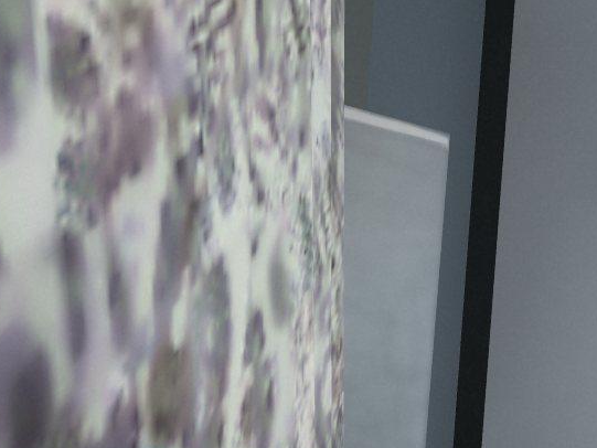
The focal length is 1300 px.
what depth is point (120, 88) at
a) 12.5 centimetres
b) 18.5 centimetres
a
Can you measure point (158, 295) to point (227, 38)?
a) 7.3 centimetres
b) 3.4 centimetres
b
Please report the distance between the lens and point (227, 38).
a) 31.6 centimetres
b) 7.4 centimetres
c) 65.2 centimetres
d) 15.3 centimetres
d
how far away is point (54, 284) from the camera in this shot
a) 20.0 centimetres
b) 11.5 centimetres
b
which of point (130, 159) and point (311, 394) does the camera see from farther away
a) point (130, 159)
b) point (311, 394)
b
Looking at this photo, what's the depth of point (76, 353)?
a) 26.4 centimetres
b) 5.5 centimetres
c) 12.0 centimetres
c
